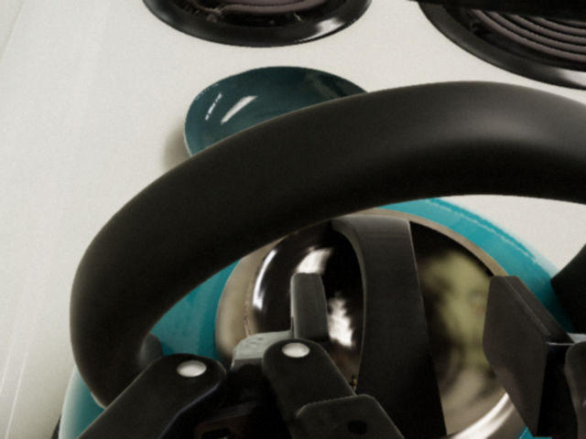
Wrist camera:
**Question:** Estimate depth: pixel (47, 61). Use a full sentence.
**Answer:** The z-distance from the camera to pixel (47, 61) is 46.2 cm.

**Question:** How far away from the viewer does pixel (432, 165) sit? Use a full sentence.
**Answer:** Along the camera's viewing axis, pixel (432, 165) is 12.8 cm out.

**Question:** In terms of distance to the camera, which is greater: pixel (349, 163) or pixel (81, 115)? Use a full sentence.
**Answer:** From the camera's viewpoint, the farther of pixel (349, 163) and pixel (81, 115) is pixel (81, 115).

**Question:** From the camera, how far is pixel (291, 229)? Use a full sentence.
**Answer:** The camera is separated from pixel (291, 229) by 13.2 cm.

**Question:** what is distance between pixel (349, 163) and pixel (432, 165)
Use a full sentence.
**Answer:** The distance from pixel (349, 163) to pixel (432, 165) is 1.6 cm.

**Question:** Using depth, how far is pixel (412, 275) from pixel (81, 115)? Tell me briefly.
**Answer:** Straight-line distance, pixel (412, 275) to pixel (81, 115): 31.9 cm.

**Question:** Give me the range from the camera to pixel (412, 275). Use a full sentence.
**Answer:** The z-distance from the camera to pixel (412, 275) is 17.8 cm.

